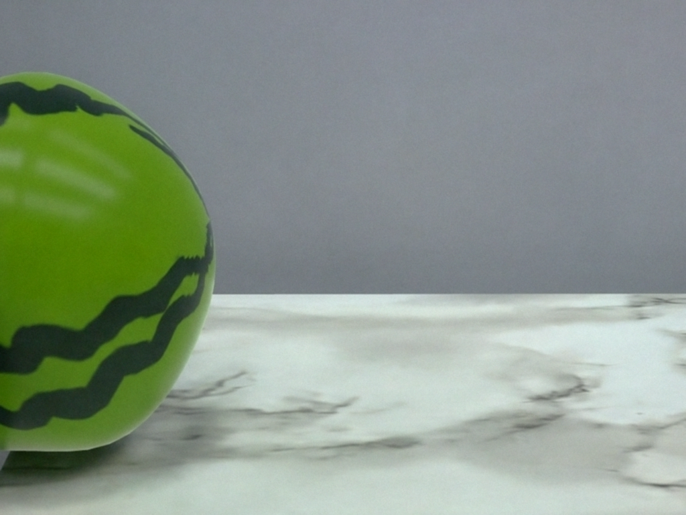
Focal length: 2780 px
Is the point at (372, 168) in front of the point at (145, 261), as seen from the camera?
No
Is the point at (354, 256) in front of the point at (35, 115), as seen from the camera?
No
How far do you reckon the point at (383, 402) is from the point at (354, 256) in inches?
3.5 inches
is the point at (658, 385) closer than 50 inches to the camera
Yes
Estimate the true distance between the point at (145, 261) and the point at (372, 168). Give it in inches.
5.8 inches
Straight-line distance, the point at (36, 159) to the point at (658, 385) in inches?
6.4 inches
